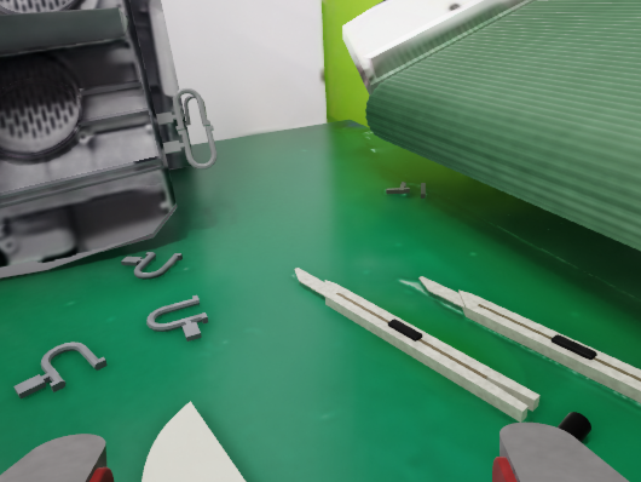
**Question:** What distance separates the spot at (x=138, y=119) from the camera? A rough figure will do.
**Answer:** It's about 15 in away.

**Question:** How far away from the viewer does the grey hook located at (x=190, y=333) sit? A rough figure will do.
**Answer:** 11 in or so.

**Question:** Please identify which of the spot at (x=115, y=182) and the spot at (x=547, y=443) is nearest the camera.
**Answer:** The spot at (x=547, y=443) is closest.

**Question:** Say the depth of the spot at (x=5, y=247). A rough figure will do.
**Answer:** Depth: 14 in.

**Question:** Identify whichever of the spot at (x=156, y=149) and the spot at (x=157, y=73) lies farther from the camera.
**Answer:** That's the spot at (x=157, y=73).

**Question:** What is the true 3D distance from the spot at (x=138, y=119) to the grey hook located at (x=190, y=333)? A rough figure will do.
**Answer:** Close to 7 in.

